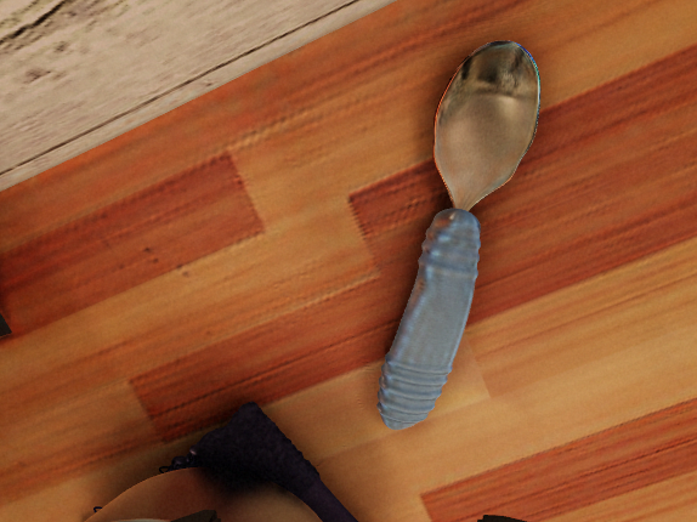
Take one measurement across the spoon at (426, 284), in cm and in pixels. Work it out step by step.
Actual size: about 12.5 cm
Edges: (380, 416), (513, 42)
Size in the image = sqrt((513 - 380)^2 + (416 - 42)^2) = 397 px
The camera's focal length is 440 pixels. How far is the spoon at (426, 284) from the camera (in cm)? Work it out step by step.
Depth = focal length * actual size / size in the image = 440 * 12.5 / 397 = 13.9 cm
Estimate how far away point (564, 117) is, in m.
0.14
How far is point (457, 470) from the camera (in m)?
0.17
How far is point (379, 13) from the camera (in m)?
0.14
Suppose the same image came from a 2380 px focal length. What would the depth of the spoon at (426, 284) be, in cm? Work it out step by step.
Depth = focal length * actual size / size in the image = 2380 * 12.5 / 397 = 74.9 cm
